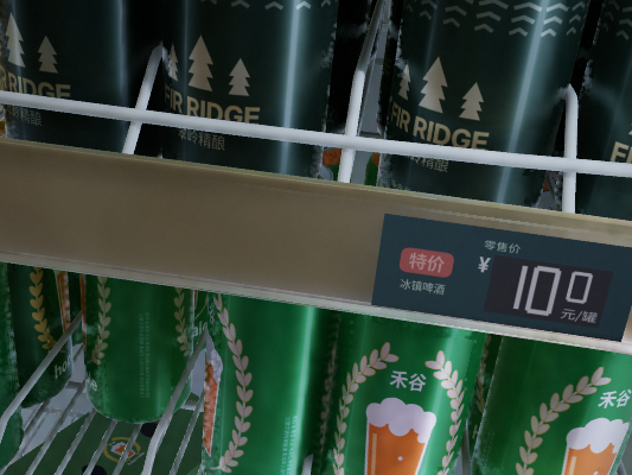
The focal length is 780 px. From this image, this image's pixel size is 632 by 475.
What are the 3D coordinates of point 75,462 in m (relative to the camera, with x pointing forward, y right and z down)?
(0.646, -0.200, 0.187)

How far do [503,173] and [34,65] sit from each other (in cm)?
17.6

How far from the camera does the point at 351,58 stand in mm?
358

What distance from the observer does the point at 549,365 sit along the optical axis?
336 mm

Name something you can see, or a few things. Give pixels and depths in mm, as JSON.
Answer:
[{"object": "wire shelf", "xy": [71, 387], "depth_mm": 506}]

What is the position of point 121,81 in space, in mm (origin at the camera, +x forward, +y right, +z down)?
(292, -73, -59)

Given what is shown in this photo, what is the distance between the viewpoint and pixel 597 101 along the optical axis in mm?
290

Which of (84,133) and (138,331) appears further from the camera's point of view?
(138,331)

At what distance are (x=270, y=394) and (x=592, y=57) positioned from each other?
19.7 cm

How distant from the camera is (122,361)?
444 mm

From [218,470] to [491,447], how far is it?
134 mm

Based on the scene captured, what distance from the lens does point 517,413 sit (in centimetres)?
35.5

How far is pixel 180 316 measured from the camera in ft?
1.471

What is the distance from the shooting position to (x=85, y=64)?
0.284 metres

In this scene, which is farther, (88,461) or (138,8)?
(88,461)

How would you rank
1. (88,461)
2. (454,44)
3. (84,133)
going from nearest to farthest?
1. (454,44)
2. (84,133)
3. (88,461)

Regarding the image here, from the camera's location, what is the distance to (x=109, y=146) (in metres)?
0.301

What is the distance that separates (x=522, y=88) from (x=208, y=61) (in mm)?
110
